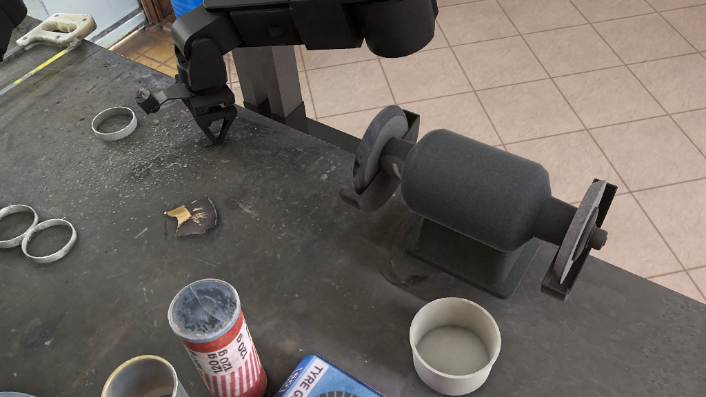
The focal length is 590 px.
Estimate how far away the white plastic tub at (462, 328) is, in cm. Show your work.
Physical size ~ 11.3 cm
Opposite edges: (430, 387), (473, 301)
Size in the image = sqrt((473 - 430)**2 + (387 - 301)**2) = 96 px
Distance from the camera = focal length * physical size / size in the image = 590 * 11.3 / 96 = 69.4 cm
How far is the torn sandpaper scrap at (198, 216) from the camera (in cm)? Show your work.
Physical size ~ 6.0 cm
Opposite edges: (177, 225), (215, 210)
Size in the image = sqrt((215 - 177)**2 + (225 - 210)**2) = 41 px
Distance from the camera = focal length * physical size / size in the image = 590 * 6.0 / 41 = 86.3 cm
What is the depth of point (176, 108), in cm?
107.8
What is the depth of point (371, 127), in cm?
71.1
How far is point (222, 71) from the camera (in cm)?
88.8
